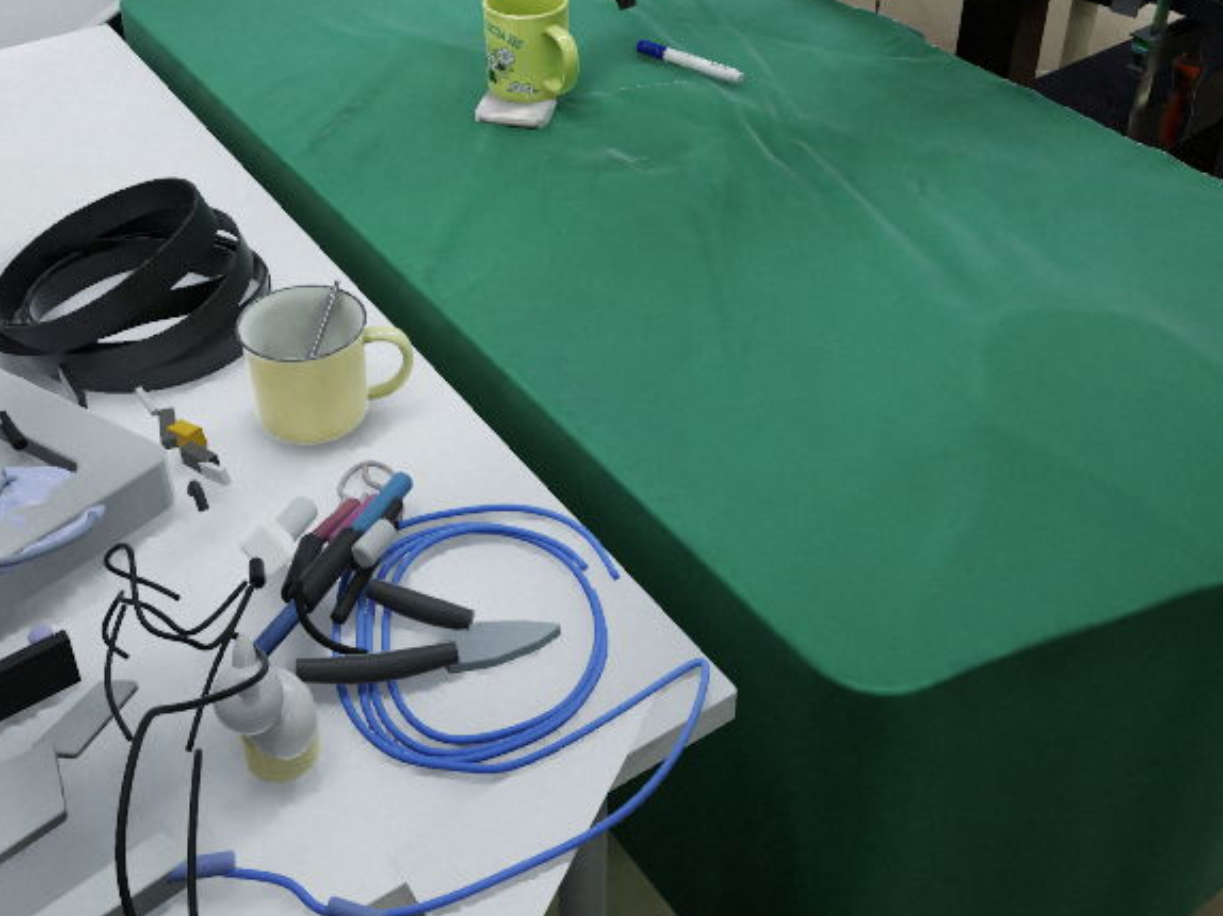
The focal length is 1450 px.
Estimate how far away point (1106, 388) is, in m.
1.05
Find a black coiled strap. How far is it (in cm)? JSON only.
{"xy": [201, 363], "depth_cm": 114.8}
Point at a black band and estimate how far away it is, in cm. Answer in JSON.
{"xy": [169, 348], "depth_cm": 112.1}
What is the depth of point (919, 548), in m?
0.95
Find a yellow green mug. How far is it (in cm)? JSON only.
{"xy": [542, 35], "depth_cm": 142.4}
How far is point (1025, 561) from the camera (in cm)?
92.8
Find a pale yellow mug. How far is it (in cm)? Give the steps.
Position in the image: (286, 316)
Endpoints: (249, 378), (408, 338)
Span in the image = sqrt((408 - 249)^2 + (378 - 338)^2) = 164 px
Physical span ≈ 12.0 cm
Distance from the camera = focal length * physical span / span in the image = 1450 * 12.0 / 164 = 106.1 cm
